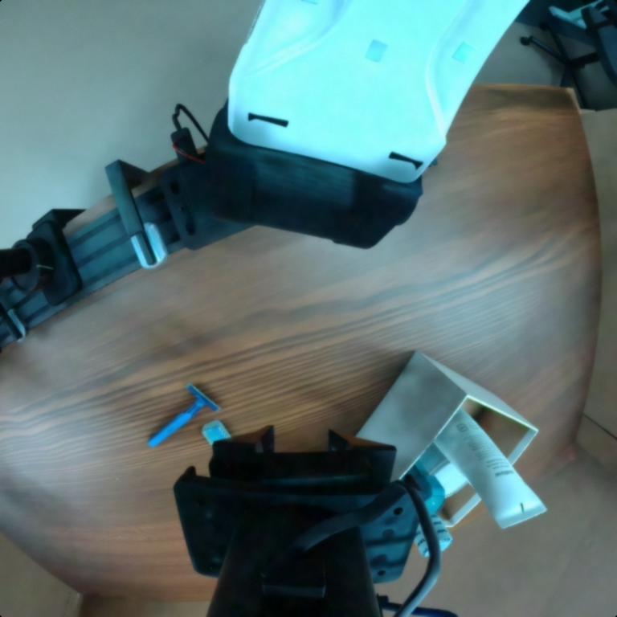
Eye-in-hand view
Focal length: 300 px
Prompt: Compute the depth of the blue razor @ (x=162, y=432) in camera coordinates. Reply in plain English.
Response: From the viewpoint of this photo, the blue razor @ (x=162, y=432) is 0.295m away.

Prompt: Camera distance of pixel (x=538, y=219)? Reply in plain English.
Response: The z-distance from the camera to pixel (x=538, y=219) is 0.315m.

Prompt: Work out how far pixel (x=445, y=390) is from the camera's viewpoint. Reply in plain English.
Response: Relative to the camera, pixel (x=445, y=390) sits at a depth of 0.262m.

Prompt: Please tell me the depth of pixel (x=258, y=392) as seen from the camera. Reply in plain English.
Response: Looking through the camera, pixel (x=258, y=392) is about 0.314m away.

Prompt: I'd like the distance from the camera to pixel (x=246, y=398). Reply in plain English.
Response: The depth of pixel (x=246, y=398) is 0.313m.

